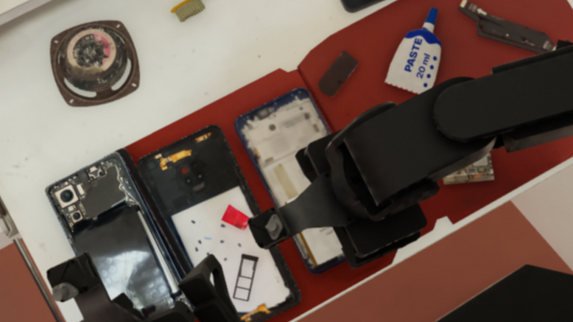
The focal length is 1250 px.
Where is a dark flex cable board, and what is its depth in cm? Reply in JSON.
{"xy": [538, 42], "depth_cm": 117.7}
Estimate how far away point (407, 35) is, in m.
1.157
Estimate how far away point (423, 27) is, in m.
1.160
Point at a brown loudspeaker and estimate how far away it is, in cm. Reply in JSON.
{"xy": [102, 50], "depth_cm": 112.7}
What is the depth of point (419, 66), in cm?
115.4
